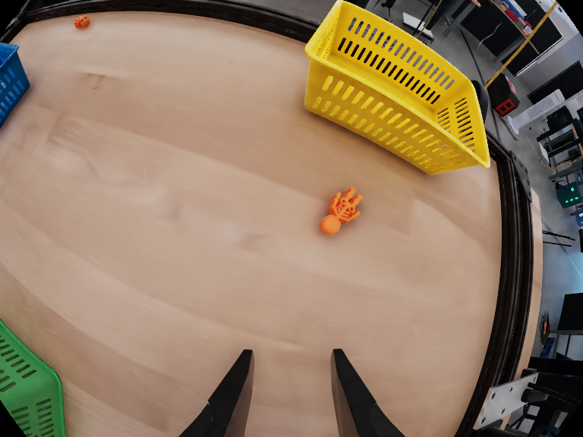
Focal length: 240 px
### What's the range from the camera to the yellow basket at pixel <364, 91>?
approx. 12.2 cm

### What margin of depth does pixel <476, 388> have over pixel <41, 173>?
approx. 4.0 cm

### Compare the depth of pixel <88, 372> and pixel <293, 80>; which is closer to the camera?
pixel <88, 372>

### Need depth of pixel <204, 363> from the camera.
approx. 11.6 cm

